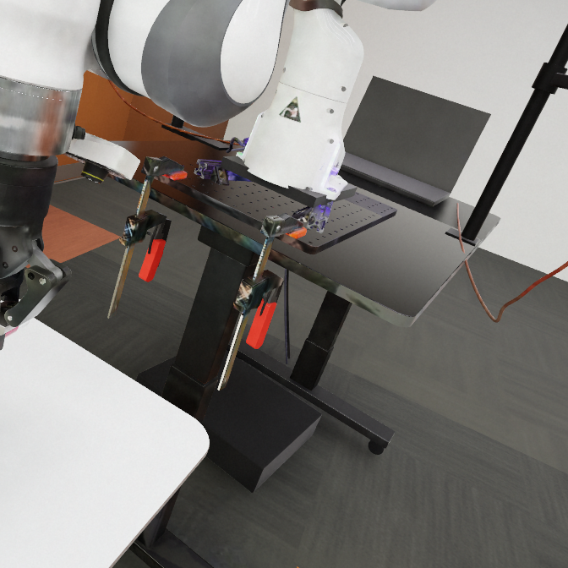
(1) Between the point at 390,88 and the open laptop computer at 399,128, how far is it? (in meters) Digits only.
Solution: 0.12
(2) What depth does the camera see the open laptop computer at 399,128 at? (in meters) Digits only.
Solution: 1.59
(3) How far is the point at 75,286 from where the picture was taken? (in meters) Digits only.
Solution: 2.00
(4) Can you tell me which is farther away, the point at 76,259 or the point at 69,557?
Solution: point at 76,259
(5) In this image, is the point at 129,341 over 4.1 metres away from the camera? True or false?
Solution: False.
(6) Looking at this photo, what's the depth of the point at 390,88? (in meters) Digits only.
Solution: 1.60
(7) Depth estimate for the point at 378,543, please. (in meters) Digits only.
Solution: 1.43
